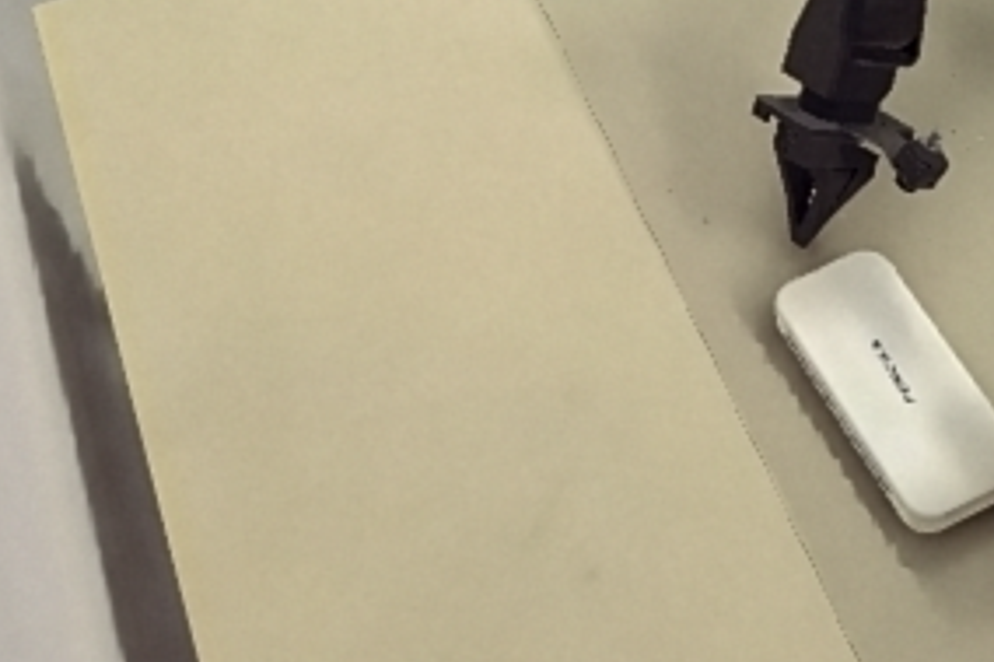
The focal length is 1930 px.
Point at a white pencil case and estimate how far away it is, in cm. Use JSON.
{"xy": [915, 464], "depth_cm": 125.3}
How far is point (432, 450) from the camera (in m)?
1.33
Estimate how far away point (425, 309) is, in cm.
139.8
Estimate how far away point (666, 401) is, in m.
1.33
